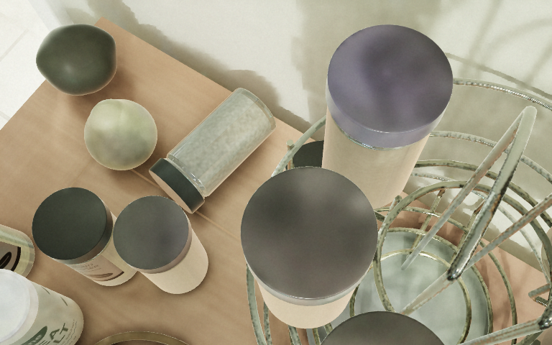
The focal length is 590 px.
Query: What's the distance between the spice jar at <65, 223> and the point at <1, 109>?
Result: 126.2cm
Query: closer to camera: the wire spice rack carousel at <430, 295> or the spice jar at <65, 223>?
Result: the wire spice rack carousel
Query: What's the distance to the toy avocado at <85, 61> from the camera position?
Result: 43.4cm
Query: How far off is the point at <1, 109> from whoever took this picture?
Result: 146.3cm
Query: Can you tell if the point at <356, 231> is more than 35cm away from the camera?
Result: nope
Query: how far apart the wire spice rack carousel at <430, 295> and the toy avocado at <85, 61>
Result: 33.1cm
